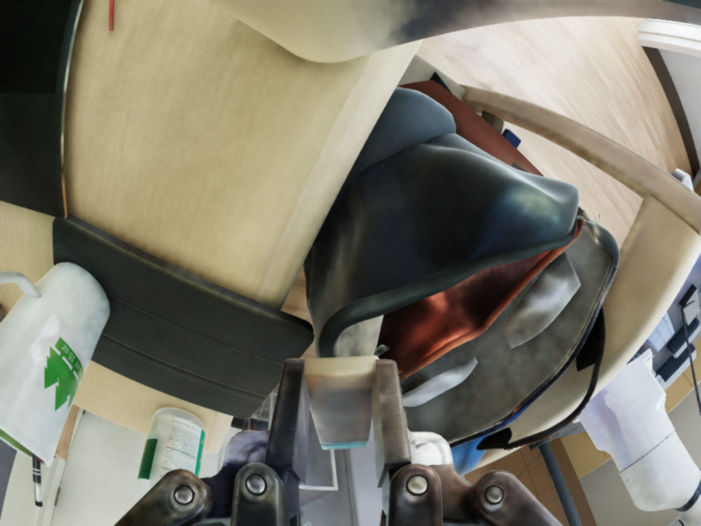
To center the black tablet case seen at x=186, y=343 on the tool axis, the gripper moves 15 cm left and 10 cm down.
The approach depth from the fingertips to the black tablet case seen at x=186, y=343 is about 10 cm.
